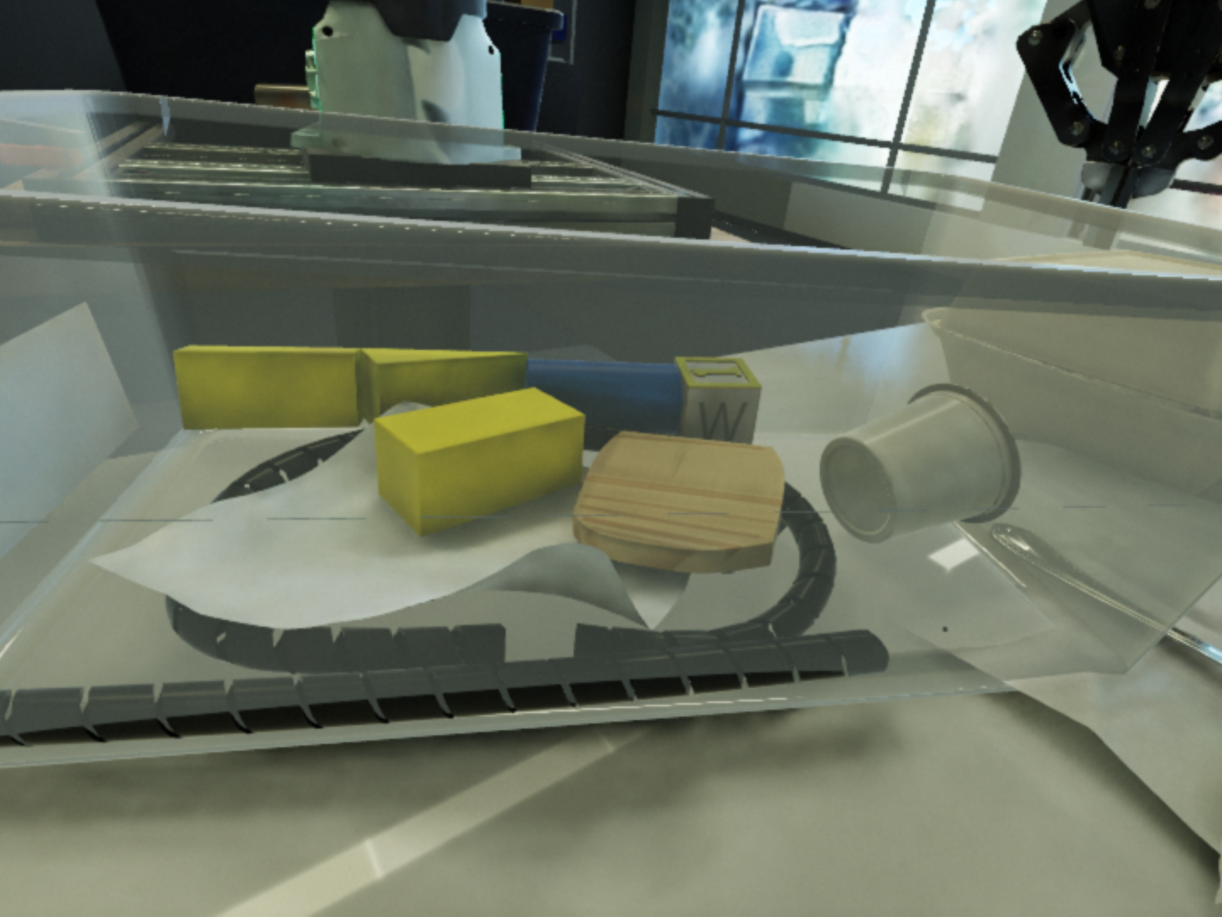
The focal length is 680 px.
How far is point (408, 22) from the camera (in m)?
0.49
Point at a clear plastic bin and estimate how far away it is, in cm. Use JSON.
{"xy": [28, 384], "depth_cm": 9.0}
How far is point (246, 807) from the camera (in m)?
0.13
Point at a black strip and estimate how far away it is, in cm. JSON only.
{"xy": [358, 710], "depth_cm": 13.7}
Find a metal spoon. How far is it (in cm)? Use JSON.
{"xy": [1195, 646], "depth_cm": 19.2}
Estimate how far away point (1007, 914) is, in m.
0.13
